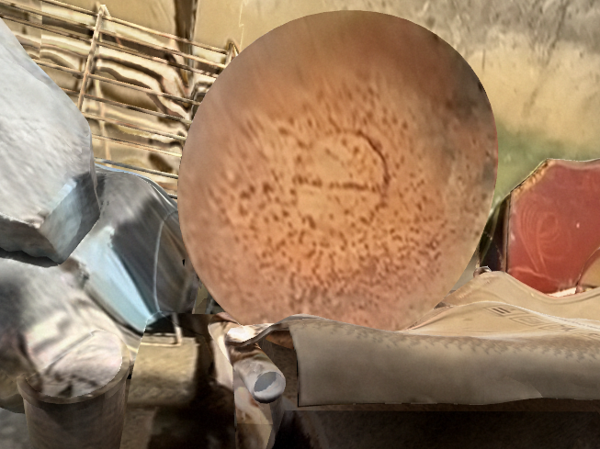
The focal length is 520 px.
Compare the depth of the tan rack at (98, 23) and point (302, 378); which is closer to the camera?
point (302, 378)
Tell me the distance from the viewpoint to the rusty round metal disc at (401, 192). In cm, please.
64.4
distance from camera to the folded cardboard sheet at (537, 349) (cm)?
46.8
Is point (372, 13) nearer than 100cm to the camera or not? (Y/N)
Y
